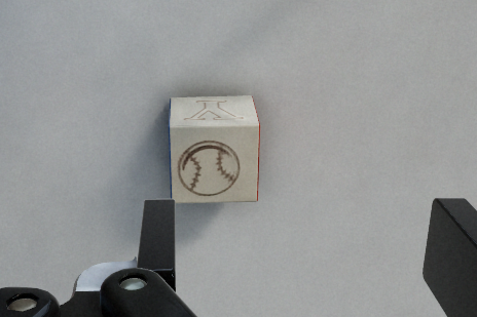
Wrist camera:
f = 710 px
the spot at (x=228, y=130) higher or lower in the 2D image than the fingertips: Higher.
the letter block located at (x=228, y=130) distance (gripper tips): 73 mm.
